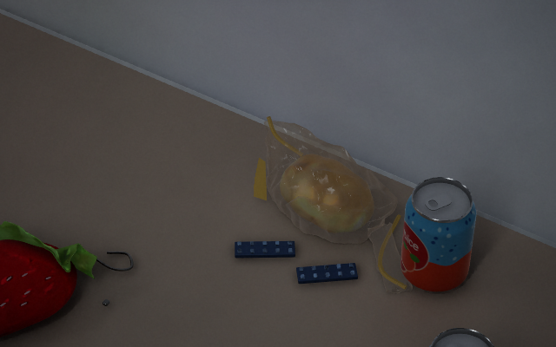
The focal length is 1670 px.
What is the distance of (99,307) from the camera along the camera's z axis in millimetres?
1462

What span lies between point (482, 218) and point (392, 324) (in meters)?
0.156

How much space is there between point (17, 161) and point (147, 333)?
24.9 cm

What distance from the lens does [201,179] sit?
5.164 feet

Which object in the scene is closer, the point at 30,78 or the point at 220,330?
the point at 220,330

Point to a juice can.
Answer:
(433, 256)

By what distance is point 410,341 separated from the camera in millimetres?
1438

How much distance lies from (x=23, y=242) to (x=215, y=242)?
0.173 metres

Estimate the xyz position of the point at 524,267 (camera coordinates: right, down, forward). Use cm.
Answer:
(22.1, 8.5, 149.9)

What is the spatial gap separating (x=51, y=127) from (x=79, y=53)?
0.112 m

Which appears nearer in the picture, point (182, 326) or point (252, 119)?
point (182, 326)

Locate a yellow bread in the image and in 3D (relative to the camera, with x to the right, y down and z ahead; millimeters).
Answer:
[314,170], at (33, -3, 1507)

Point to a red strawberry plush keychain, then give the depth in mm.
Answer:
[27,286], 1417 mm

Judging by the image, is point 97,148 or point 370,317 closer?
point 370,317

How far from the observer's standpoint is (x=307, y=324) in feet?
4.759

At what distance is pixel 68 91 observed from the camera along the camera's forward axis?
1658 mm

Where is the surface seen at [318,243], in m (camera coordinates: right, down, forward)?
(0.037, 0.064, 1.517)

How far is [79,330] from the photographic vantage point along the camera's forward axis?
1444 mm

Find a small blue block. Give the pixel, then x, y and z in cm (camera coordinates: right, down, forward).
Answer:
[319,271], at (3.7, 8.8, 148.7)

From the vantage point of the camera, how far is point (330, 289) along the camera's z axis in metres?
1.479

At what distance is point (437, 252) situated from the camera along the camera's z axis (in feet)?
4.704
